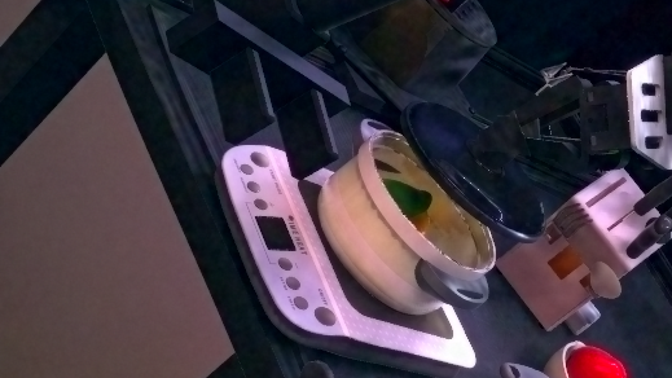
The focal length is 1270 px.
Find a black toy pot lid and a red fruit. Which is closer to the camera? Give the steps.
Black toy pot lid: pixel (461, 170), depth ~ 76.6 cm
Red fruit: pixel (596, 369), depth ~ 99.5 cm
Compare the depths: 76.6 < 99.5
Closer to the camera: black toy pot lid
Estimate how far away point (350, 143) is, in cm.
101.9
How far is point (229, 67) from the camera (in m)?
0.55
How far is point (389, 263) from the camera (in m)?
0.79
